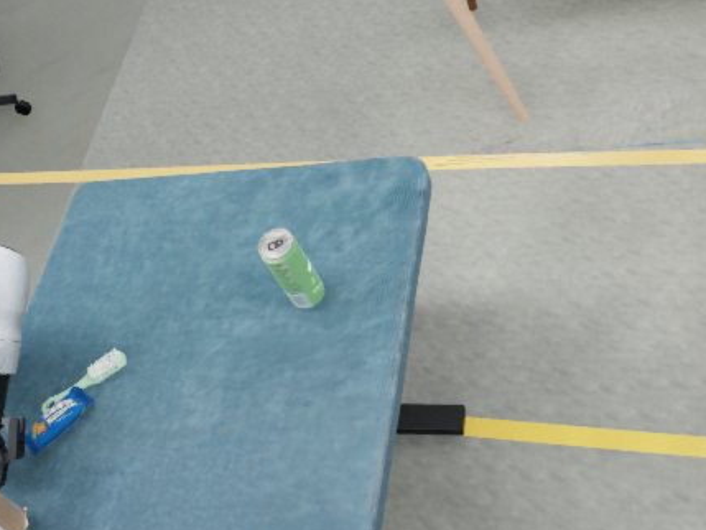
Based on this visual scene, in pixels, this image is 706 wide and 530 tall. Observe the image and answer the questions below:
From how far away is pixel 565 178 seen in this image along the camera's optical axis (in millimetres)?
2244

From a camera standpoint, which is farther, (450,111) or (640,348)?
(450,111)

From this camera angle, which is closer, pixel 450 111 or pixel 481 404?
pixel 481 404

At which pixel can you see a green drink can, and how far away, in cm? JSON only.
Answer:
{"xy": [295, 260], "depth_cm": 120.2}

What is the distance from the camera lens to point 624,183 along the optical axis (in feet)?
7.141

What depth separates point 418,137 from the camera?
8.177 feet

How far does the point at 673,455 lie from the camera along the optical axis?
174.0cm

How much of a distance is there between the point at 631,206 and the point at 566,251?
0.208 meters

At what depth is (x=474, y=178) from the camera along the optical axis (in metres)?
2.339

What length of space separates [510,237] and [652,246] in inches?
14.20

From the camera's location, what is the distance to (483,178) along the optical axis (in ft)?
7.643

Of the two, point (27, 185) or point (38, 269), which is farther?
point (27, 185)

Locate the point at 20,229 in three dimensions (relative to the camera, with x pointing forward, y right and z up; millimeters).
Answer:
(2799, -1110, 113)

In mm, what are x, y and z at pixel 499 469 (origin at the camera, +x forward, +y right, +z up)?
(1838, 337, -470)

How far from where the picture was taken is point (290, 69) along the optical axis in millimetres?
2845

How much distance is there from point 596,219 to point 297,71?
120.2 cm

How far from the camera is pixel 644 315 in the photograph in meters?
1.946

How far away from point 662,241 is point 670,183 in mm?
184
